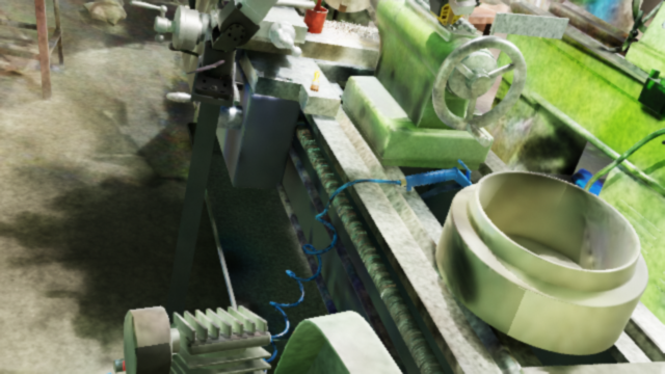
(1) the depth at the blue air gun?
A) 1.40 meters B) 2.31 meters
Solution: A
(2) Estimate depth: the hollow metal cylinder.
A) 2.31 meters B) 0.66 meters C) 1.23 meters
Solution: C
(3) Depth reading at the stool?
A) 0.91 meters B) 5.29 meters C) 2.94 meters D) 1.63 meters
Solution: C
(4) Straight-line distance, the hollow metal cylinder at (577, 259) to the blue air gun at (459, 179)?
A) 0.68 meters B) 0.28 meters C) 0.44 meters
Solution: B
